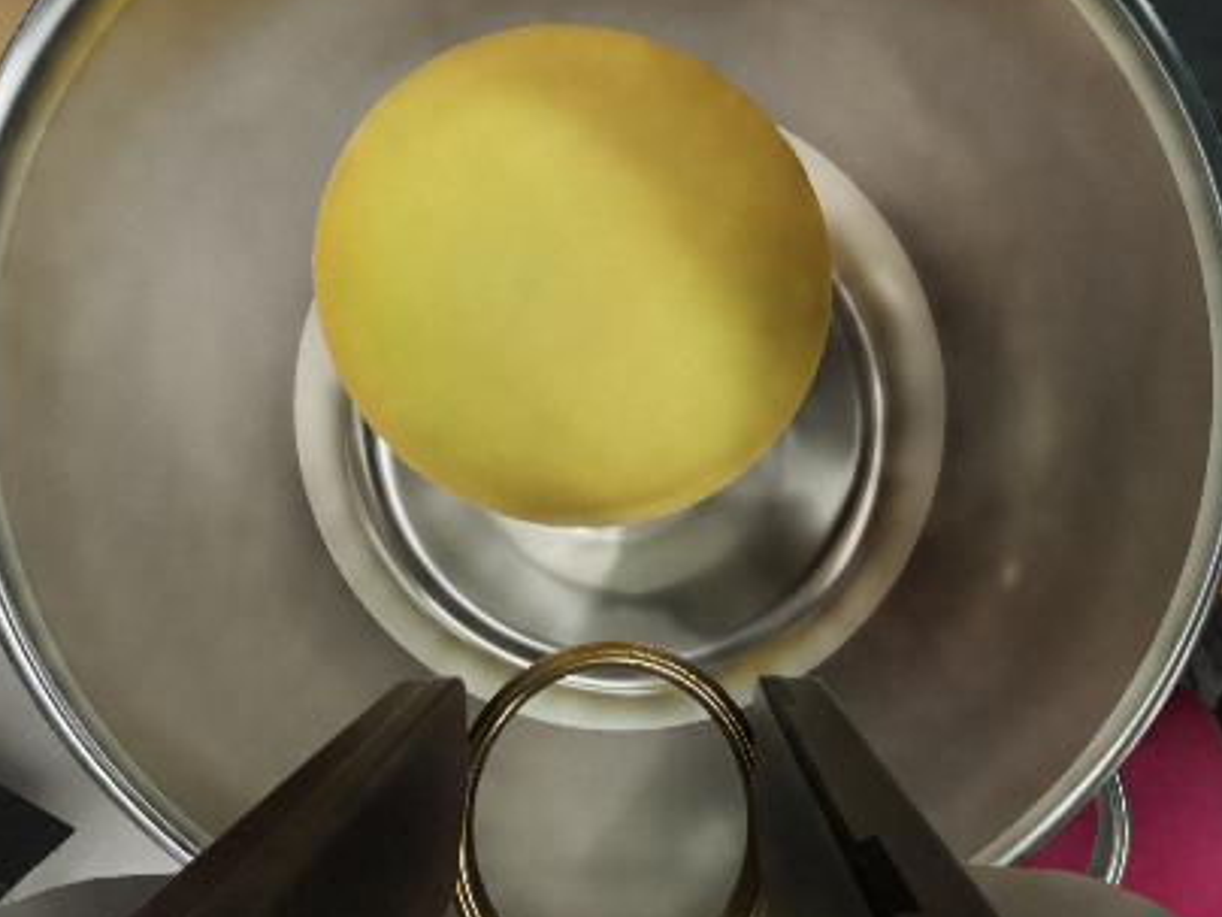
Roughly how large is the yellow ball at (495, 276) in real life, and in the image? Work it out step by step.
Actual span ≈ 5.2 cm
Opposite edges: (315, 276), (831, 276)
Span in the image = 831 - 315 = 516 px
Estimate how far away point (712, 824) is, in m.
0.096
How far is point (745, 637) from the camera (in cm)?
12.7
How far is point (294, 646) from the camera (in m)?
0.091
